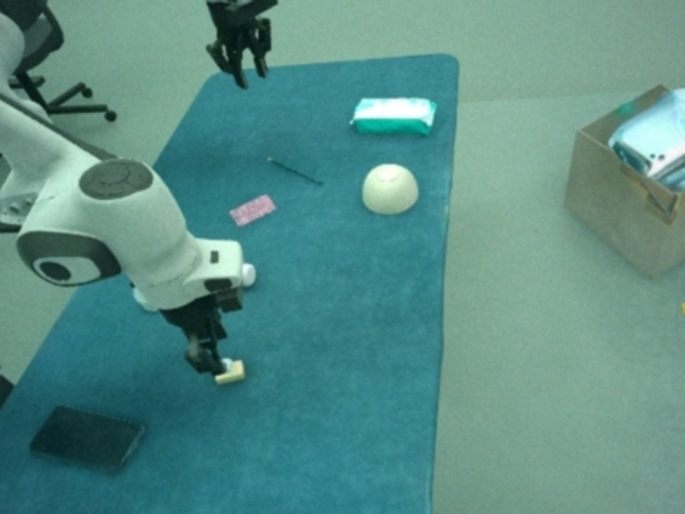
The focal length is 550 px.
> What's the range from the camera to the black smartphone at [87, 444], in millimetres?
Roughly 826 millimeters.
> How much deeper does the pink patterned rectangle at [260, 209] sit in the image than pixel [428, 296], in millimetres?
Roughly 219 millimeters.
> whats closer to the camera pixel [304, 233] or pixel [14, 261]
Pixel [304, 233].
> Please report the distance between the lens and pixel [296, 363]. (in millimetres)
Roughly 869 millimeters.
> Farther one, pixel [77, 319] or pixel [394, 391]?
Pixel [77, 319].
> I want to know how far pixel [264, 376] is from the camera. (in millimetres)
Roughly 864 millimeters.
